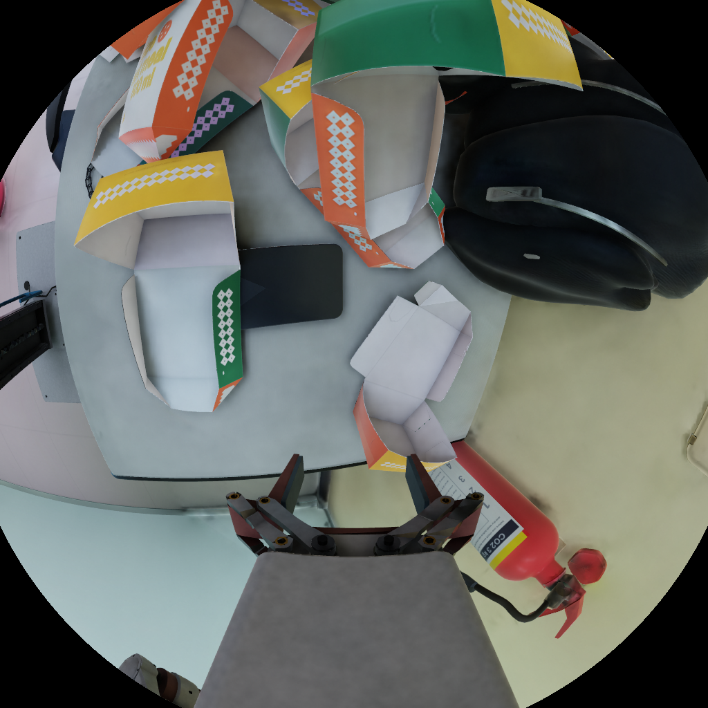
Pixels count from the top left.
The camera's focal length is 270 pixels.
The camera depth at the spot at column 355, row 581 is 72 mm.
Looking through the camera, the red fire extinguisher at pixel column 511, row 524 is about 280 mm away.
The straight-line distance between the red fire extinguisher at pixel column 511, row 524 and the takeaway box at pixel column 177, row 315 is 474 mm.
Looking through the camera, the takeaway box at pixel column 177, row 315 is about 210 mm away.
From where the picture was taken, the half folded cardboard box at pixel column 387, row 420 is about 361 mm away.
The depth of the spot at column 185, row 101 is 84 mm.
Between the spot at column 456, row 224 and the spot at column 583, row 317, the lens is nearest to the spot at column 456, row 224.
